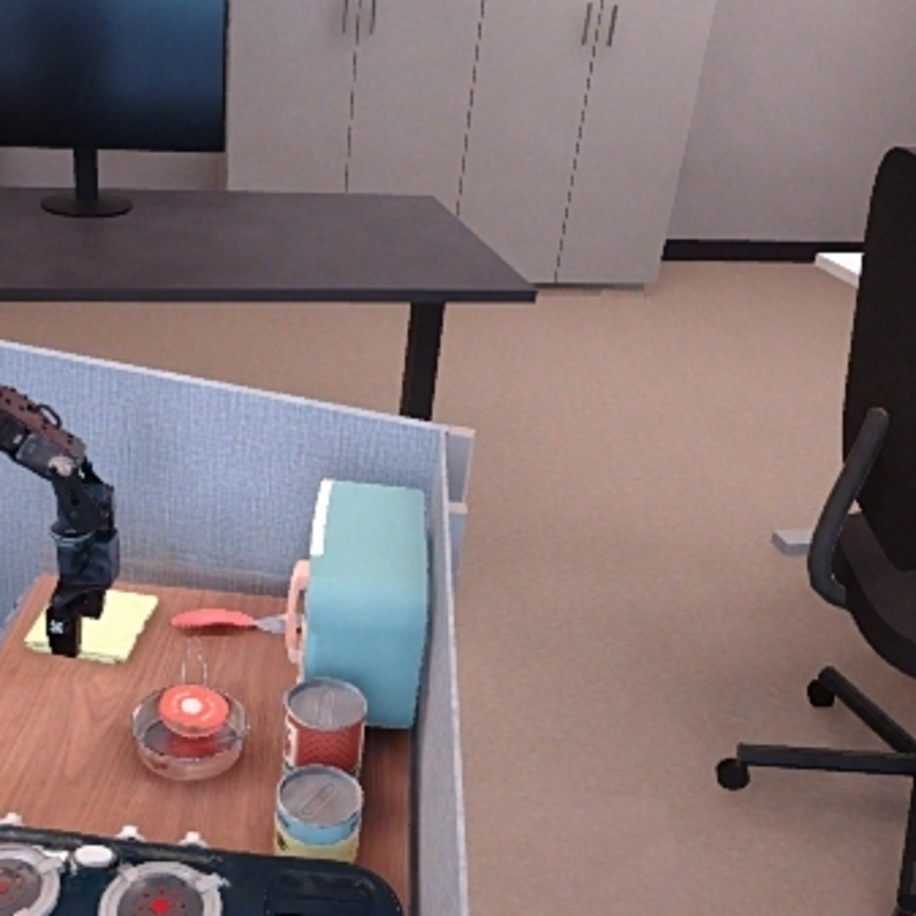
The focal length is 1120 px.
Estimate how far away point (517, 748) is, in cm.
208.6
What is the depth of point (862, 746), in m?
2.159
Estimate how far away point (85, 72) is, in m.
2.319
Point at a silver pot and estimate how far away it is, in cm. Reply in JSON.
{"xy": [169, 746], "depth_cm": 96.4}
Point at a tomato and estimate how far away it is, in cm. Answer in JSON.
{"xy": [202, 713], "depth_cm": 96.2}
